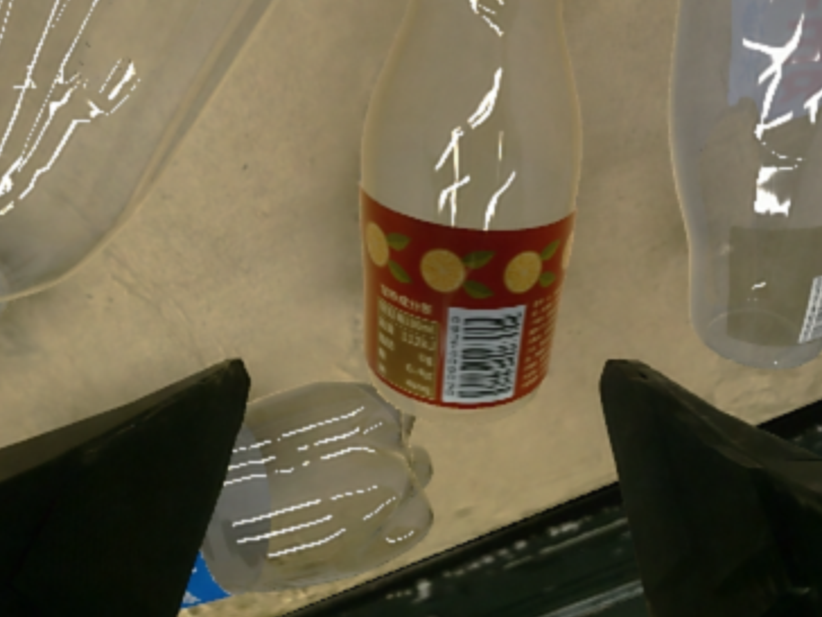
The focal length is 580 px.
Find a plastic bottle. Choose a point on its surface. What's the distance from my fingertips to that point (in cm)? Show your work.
Where the fingertips would meet: at (434, 349), depth ≈ 14.2 cm
Plastic bottle: at (495, 14), depth ≈ 12.5 cm
Ahead = object depth − fingertip depth = 12.5 − 14.2 = -1.7 cm
Right of the fingertips ≈ 1.5 cm
Down from the fingertips ≈ -7.5 cm
Straight-line distance = √(ahead² + right² + down²) = √((-1.7)² + 1.5² + (-7.5)²) = 7.8 cm
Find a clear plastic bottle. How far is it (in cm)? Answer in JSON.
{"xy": [814, 57], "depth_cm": 13.0}
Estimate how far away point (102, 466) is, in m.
0.088
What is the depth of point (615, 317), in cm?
22.5
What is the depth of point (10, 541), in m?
0.072
